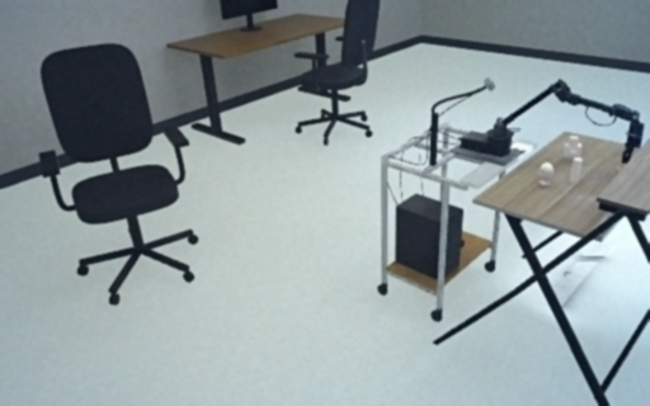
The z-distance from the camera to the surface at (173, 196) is 2.68 m.
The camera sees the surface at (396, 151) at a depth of 2.36 m.
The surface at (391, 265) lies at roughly 2.57 m from the camera.
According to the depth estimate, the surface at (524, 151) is 2.28 m from the camera.
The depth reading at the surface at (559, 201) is 1.91 m.
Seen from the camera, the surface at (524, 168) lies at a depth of 2.16 m.
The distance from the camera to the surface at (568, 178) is 2.06 m.
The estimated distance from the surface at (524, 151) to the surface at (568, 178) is 0.26 m.
